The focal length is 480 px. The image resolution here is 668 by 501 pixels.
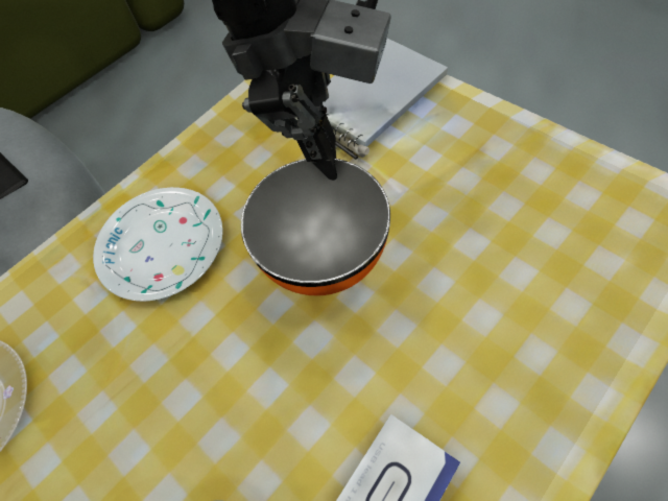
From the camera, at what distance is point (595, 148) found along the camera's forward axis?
0.540 meters

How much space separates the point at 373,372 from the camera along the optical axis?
440 millimetres

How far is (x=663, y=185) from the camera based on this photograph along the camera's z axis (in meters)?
0.509

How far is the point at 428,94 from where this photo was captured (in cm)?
60.6

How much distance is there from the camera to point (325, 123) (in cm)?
39.4

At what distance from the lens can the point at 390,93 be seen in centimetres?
59.3

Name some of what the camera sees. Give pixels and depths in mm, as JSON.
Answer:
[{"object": "orange steel bowl", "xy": [352, 227], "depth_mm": 443}, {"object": "white painted plate", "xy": [150, 230], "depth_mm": 537}]

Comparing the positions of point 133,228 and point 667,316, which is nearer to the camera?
point 667,316

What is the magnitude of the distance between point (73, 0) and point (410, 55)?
90.6cm

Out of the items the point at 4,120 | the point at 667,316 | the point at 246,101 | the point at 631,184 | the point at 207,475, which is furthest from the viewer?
the point at 4,120

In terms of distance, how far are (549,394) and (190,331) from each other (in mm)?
337

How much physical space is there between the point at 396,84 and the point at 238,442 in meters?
0.446

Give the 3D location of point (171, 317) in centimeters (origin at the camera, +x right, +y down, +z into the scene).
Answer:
(-16.4, 6.8, 48.6)

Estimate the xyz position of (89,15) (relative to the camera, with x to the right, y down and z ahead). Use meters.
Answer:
(-0.584, -0.562, 1.148)

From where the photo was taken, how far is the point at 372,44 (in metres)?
0.303

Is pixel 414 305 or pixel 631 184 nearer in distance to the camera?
pixel 414 305

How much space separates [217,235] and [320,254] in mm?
134

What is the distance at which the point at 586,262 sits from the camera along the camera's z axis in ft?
1.553
